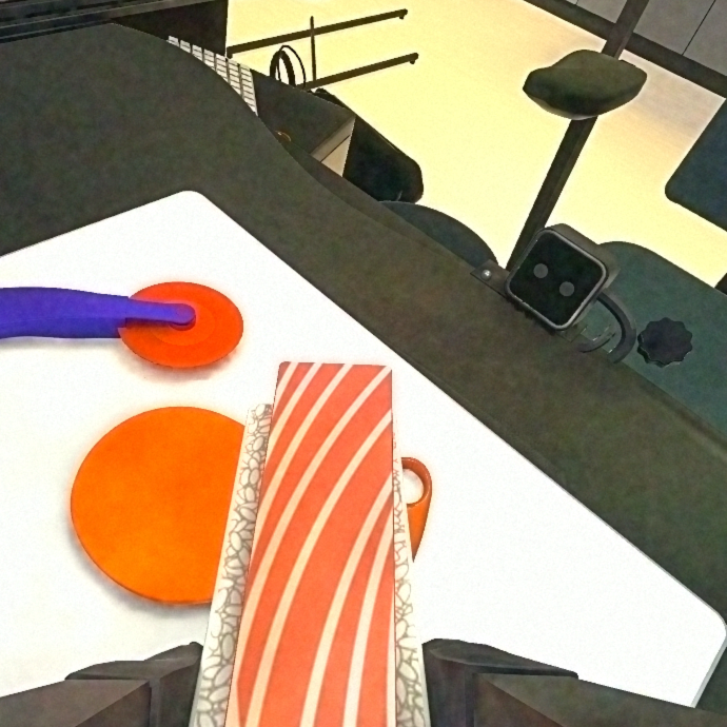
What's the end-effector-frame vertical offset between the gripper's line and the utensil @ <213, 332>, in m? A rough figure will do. In the eye-in-hand camera, the up/down gap between the gripper's aim and the utensil @ <213, 332> is 0.05 metres up.
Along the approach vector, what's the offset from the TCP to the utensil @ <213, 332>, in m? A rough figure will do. The approach-axis offset between the TCP and the utensil @ <213, 332> is 0.20 metres.
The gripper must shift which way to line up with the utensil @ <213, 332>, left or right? From the hand's current position, the utensil @ <213, 332> is to the left.
